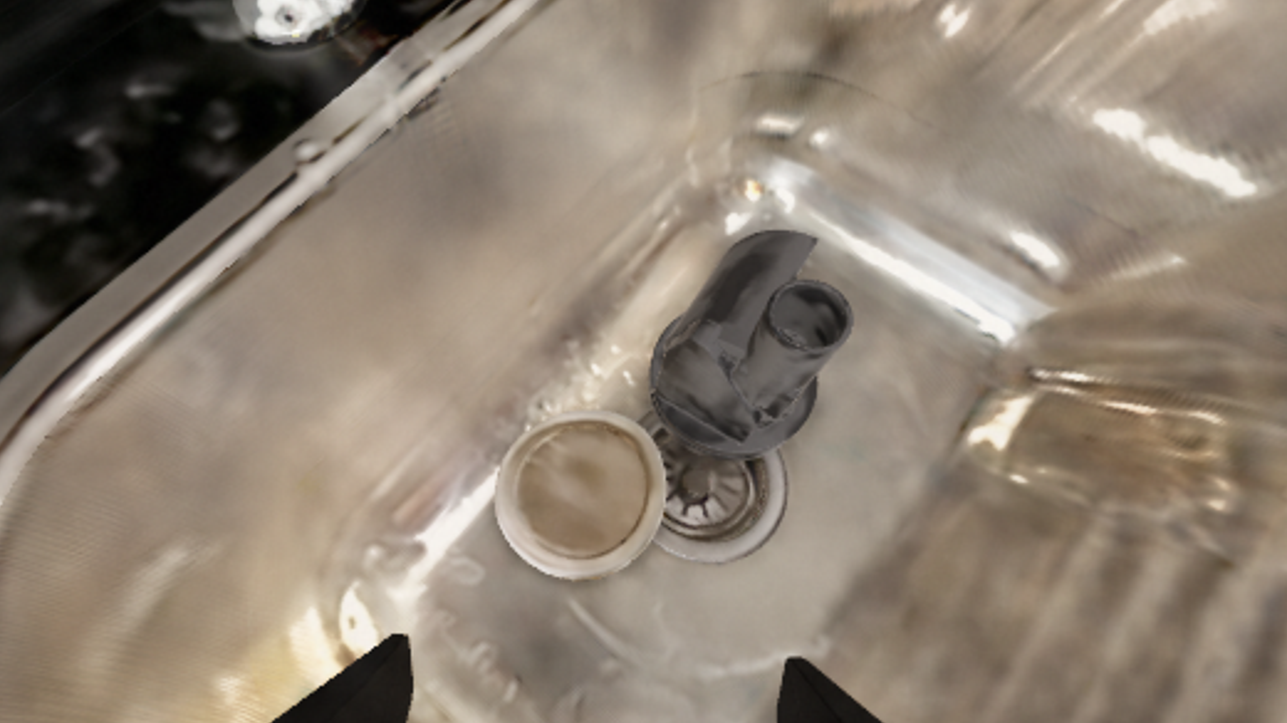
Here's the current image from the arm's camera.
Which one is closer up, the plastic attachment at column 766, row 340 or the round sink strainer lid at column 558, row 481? plastic attachment
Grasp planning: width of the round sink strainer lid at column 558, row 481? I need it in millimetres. 95
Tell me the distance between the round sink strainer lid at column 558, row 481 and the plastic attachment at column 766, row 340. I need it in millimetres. 150
